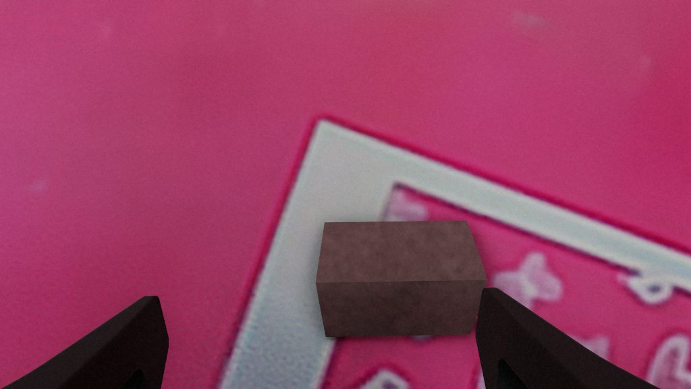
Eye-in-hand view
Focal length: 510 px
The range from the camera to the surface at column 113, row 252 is 155 mm.
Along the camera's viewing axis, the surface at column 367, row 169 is 159 mm out.
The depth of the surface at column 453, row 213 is 158 mm.
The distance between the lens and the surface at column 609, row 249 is 158 mm.
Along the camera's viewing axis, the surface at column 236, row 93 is 160 mm out.
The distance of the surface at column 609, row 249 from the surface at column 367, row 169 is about 79 mm.
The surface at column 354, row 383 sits 153 mm from the camera.
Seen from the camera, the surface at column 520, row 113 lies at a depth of 161 mm.
